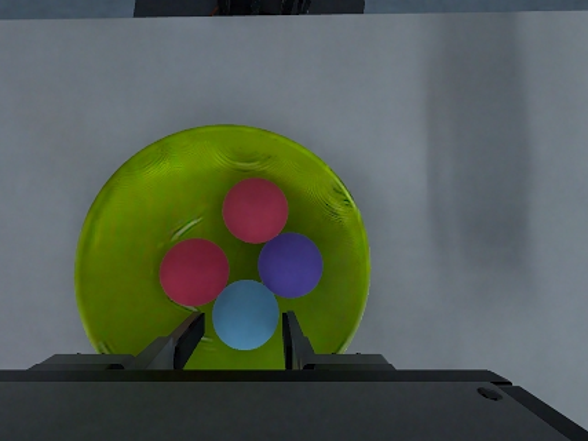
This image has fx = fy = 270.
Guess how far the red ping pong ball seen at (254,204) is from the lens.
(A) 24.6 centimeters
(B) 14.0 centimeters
B
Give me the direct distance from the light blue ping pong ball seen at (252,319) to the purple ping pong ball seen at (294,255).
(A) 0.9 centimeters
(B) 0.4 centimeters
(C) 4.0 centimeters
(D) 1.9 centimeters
C
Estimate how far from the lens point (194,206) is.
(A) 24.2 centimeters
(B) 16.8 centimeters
B
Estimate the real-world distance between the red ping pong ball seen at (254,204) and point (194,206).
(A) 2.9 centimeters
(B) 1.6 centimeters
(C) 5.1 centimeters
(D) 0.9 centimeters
C
